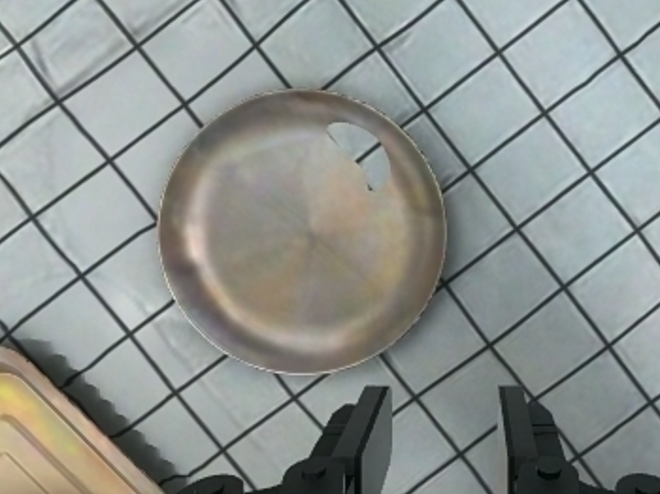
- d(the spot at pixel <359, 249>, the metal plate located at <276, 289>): 46 mm
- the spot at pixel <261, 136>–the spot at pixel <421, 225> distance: 90 mm
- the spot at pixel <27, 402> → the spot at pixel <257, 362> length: 121 mm
